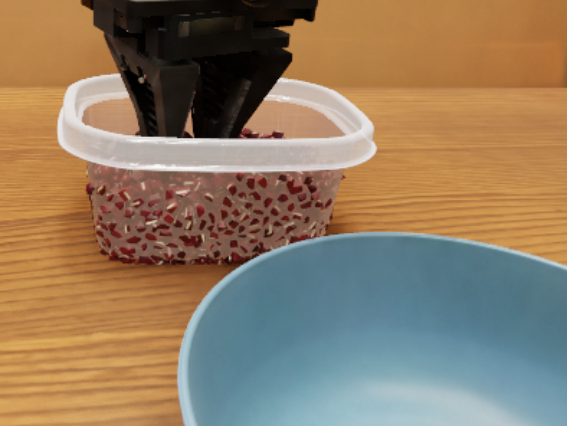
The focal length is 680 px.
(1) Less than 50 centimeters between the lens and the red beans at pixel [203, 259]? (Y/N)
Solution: Y
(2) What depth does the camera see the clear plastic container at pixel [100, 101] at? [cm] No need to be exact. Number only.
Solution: 38
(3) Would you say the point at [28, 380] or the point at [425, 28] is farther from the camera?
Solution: point at [425, 28]
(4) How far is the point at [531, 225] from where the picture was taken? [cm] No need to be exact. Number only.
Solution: 45
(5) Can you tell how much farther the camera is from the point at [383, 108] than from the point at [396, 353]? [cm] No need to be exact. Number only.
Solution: 38
